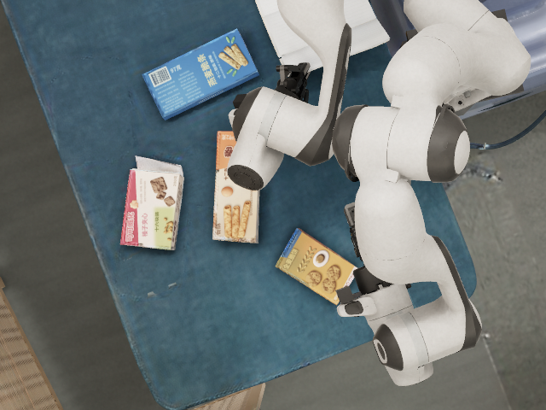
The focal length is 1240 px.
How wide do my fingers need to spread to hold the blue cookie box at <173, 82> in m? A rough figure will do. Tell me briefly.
The blue cookie box at <173, 82>: about 0.1 metres.

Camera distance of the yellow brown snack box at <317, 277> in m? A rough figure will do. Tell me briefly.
Around 2.5 metres.

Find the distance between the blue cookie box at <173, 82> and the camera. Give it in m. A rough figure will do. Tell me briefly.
Close to 2.5 metres.

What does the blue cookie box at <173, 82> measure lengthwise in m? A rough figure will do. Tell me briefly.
About 0.2 metres, I think.

